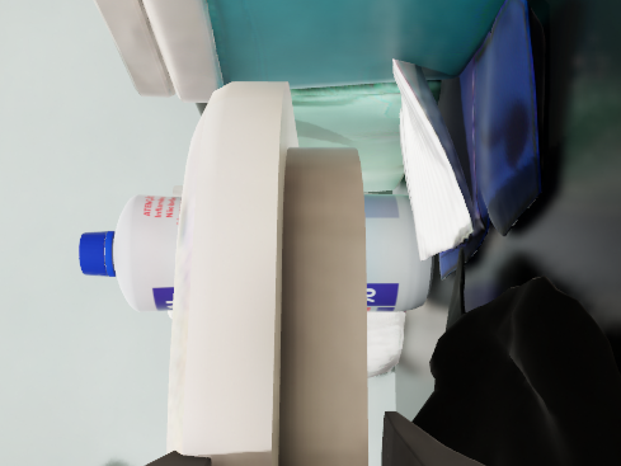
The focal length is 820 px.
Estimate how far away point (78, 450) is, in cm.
74.9
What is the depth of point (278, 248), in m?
0.151
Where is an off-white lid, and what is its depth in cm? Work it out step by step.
Pixel: (300, 380)
Opposite edges: (172, 317), (366, 317)
Size in the image = 366 - 172 = 194 px
True size ~ 3.7 cm
Distance from the camera = focal length * true size / size in the image = 820 * 3.7 / 194 = 15.6 cm
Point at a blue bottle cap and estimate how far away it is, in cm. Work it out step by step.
Pixel: (95, 246)
Opposite edges: (92, 232), (94, 275)
Size in the image = sqrt((94 - 92)**2 + (275 - 232)**2) = 43 px
True size ~ 3.0 cm
Distance from the camera = focal length * true size / size in the image = 820 * 3.0 / 43 = 57.2 cm
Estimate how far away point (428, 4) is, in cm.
34.8
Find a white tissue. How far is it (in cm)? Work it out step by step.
Pixel: (451, 199)
Opposite edges: (417, 64), (449, 248)
Size in the image = sqrt((449 - 417)**2 + (248 - 64)**2) = 187 px
True size ~ 9.8 cm
Distance from the camera = focal length * true size / size in the image = 820 * 9.8 / 187 = 43.0 cm
